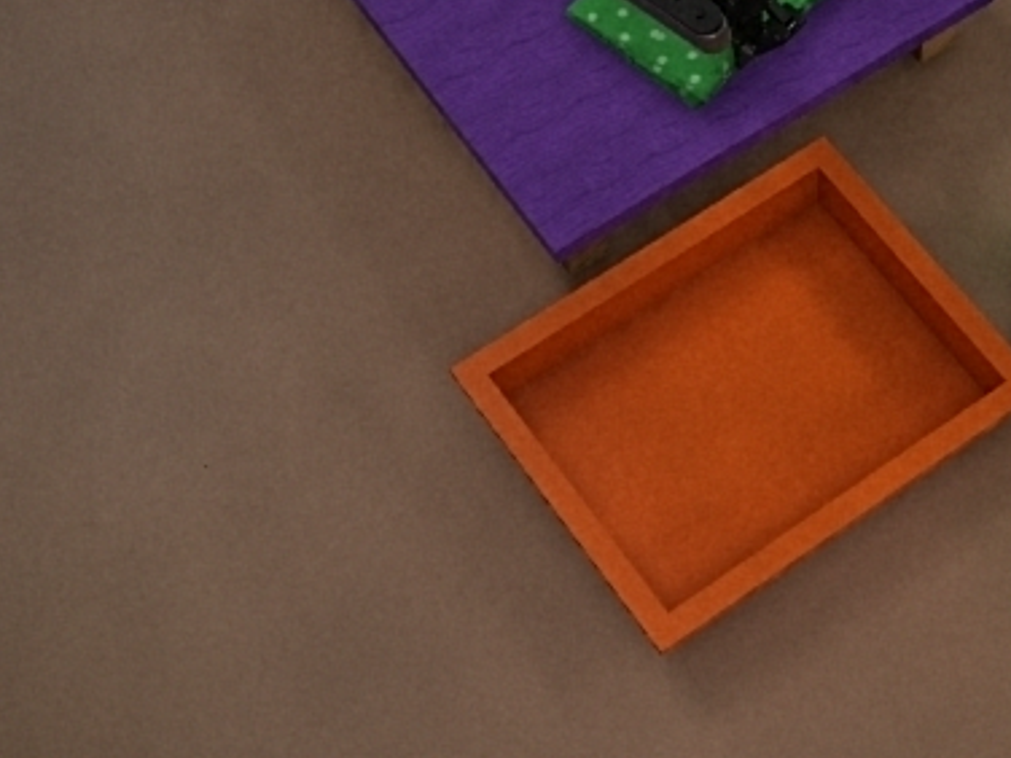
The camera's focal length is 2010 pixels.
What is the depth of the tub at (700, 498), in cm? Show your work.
Physical span ≈ 37.4 cm
Edge pixels: (556, 513), (928, 255)
Apparent span = √((928 - 556)² + (513 - 255)²) = 453 px
Distance from the camera = focal length · physical span / apparent span = 2010 · 37.4 / 453 = 165.9 cm
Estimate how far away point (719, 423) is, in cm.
164.5
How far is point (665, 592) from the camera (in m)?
1.580
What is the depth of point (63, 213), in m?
1.729
